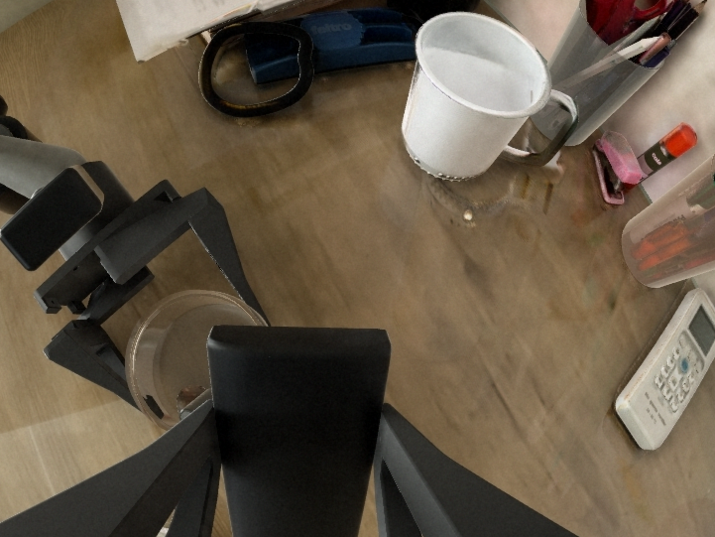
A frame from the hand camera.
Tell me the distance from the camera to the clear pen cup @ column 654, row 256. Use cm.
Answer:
28.4 centimetres
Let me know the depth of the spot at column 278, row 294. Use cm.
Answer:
28.7 centimetres
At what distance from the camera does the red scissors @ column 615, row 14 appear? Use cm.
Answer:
24.0 centimetres
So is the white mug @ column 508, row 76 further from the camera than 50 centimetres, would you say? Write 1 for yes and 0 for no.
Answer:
0
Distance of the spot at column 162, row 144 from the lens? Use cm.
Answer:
31.2 centimetres
